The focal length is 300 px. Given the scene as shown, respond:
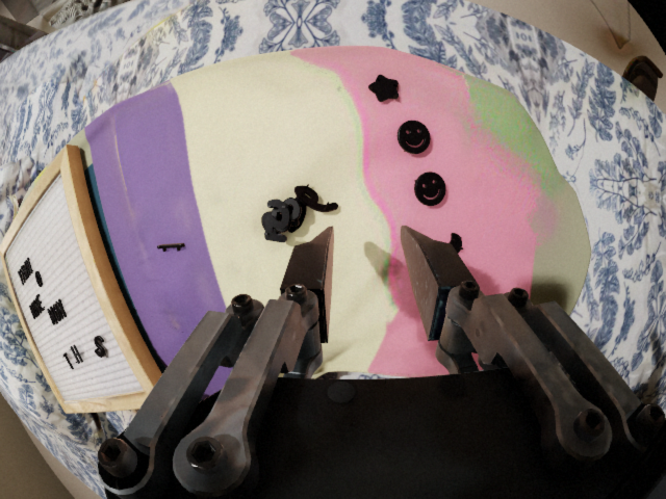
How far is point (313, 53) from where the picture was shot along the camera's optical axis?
14.3cm

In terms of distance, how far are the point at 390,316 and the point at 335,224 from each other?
2.66 inches

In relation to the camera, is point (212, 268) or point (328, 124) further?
point (212, 268)

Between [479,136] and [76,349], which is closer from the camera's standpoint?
[479,136]

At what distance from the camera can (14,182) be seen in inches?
10.45

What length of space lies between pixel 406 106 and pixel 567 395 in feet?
0.503

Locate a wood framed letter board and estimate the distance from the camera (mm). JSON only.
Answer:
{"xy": [76, 253], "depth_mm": 181}

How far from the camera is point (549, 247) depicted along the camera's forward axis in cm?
18.2

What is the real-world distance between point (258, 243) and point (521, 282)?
0.183 metres

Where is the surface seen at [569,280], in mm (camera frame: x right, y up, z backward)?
(198, -26, -192)

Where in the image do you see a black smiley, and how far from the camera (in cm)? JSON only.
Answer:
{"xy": [423, 133], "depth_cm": 14.6}

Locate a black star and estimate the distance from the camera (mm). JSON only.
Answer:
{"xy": [378, 87], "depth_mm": 143}

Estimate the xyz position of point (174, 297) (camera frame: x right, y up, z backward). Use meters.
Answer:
(-0.107, -0.033, -0.179)

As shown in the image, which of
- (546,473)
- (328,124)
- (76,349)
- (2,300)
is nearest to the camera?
(546,473)

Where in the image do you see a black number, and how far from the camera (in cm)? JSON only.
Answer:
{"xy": [312, 202], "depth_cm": 14.7}

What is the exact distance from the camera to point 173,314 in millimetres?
185

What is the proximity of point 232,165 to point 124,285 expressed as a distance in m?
0.137

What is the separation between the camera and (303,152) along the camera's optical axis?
0.148 meters

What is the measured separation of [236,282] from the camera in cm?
16.7

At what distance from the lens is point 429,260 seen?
88 millimetres

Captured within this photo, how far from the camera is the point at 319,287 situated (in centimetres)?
7.8
